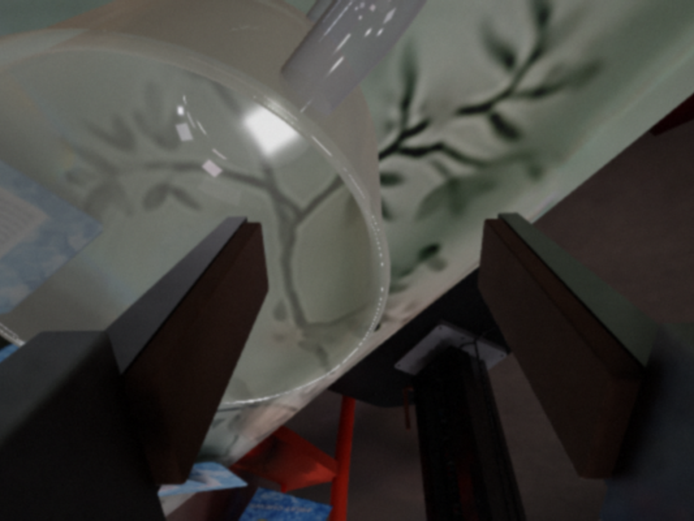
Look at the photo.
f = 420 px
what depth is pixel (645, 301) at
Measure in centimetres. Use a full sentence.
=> The depth at pixel (645, 301) is 124.5 centimetres.
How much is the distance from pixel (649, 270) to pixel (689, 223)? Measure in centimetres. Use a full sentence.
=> As the crow flies, pixel (649, 270) to pixel (689, 223) is 16.6 centimetres.
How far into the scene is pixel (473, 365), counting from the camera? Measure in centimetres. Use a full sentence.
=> Pixel (473, 365) has a depth from the camera of 88.7 centimetres.
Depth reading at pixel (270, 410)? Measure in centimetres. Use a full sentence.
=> In camera coordinates, pixel (270, 410) has a depth of 29.0 centimetres.
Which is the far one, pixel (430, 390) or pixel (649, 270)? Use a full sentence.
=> Checking pixel (430, 390) against pixel (649, 270), the farther from the camera turns out to be pixel (649, 270).
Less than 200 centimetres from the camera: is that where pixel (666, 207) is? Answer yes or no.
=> yes
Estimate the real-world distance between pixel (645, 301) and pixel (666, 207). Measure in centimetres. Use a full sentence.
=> Pixel (645, 301) and pixel (666, 207) are 34.8 centimetres apart.
